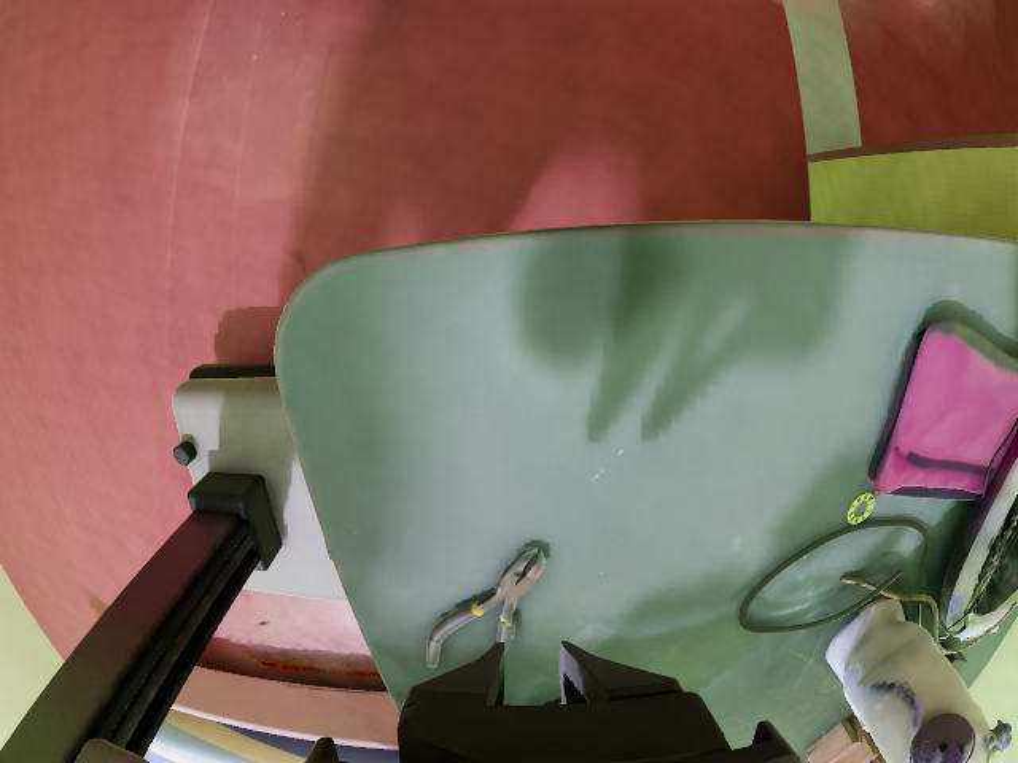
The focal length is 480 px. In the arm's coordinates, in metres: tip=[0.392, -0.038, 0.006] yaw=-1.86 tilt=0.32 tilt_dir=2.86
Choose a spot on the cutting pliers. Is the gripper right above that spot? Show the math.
Cutting pliers: pixel (508, 595)
Where the gripper would land: (527, 555)
Error right in the picture: about -0.008 m
Error up in the picture: about -0.028 m
Picture right, in the arm's axes = (cos(yaw), sin(yaw)) = (cos(-1.86), sin(-1.86)) = (-0.285, -0.958)
Picture up, in the arm's axes = (-sin(yaw), cos(yaw)) = (0.958, -0.285)
Move = error right * picture right + error up * picture up = -0.008 * (-0.285, -0.958) + (-0.028) * (0.958, -0.285) = (-0.025, 0.016) m
Goal = tip + move = (0.392, -0.038) + (-0.025, 0.016) = (0.367, -0.022) m
Length of the move = sqrt((-0.025)^2 + 0.016^2) = 0.030 m
Lined up (within 0.02 m)? 0.030 >= 0.02, so no
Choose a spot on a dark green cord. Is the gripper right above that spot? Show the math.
Dark green cord: pixel (743, 620)
Where the gripper would land: (527, 555)
Error right in the picture: about 0.138 m
Error up in the picture: about -0.068 m
Picture right, in the arm's axes = (cos(yaw), sin(yaw)) = (cos(-1.86), sin(-1.86)) = (-0.285, -0.958)
Picture up, in the arm's axes = (-sin(yaw), cos(yaw)) = (0.958, -0.285)
Move = error right * picture right + error up * picture up = 0.138 * (-0.285, -0.958) + (-0.068) * (0.958, -0.285) = (-0.104, -0.113) m
Goal = tip + move = (0.392, -0.038) + (-0.104, -0.113) = (0.288, -0.151) m
Length of the move = sqrt((-0.104)^2 + (-0.113)^2) = 0.154 m
Lined up (within 0.02 m)? 0.154 >= 0.02, so no
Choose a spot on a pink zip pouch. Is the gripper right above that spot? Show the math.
Pink zip pouch: pixel (944, 431)
Where the gripper would land: (527, 555)
Error right in the picture: about 0.241 m
Error up in the picture: about 0.064 m
Picture right, in the arm's axes = (cos(yaw), sin(yaw)) = (cos(-1.86), sin(-1.86)) = (-0.285, -0.958)
Picture up, in the arm's axes = (-sin(yaw), cos(yaw)) = (0.958, -0.285)
Move = error right * picture right + error up * picture up = 0.241 * (-0.285, -0.958) + 0.064 * (0.958, -0.285) = (-0.007, -0.249) m
Goal = tip + move = (0.392, -0.038) + (-0.007, -0.249) = (0.385, -0.287) m
Length of the move = sqrt((-0.007)^2 + (-0.249)^2) = 0.249 m
Lined up (within 0.02 m)? 0.249 >= 0.02, so no
